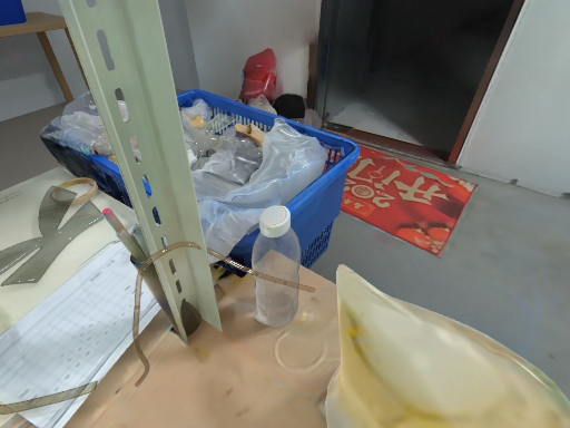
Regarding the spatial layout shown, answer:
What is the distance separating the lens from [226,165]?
2.279 ft

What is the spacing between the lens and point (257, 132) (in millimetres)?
829

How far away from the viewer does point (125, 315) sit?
43.2 centimetres

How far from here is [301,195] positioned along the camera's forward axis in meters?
0.56

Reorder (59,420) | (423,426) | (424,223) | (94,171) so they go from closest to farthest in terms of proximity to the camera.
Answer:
(423,426) < (59,420) < (94,171) < (424,223)

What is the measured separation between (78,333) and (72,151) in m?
0.42

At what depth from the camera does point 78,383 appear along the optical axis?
0.36 meters

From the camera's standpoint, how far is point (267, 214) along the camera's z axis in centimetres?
33.7

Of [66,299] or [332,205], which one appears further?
[332,205]

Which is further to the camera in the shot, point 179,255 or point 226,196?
point 226,196

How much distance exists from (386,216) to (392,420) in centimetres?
161.4

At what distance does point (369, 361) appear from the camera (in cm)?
25.5

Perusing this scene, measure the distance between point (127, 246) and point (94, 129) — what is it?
0.46 meters

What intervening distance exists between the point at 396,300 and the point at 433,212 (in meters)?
1.72

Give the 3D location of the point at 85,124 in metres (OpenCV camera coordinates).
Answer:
(-0.426, -0.191, 0.654)

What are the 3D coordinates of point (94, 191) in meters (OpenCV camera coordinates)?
(-0.399, -0.048, 0.641)

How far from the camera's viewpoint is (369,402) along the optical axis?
255mm
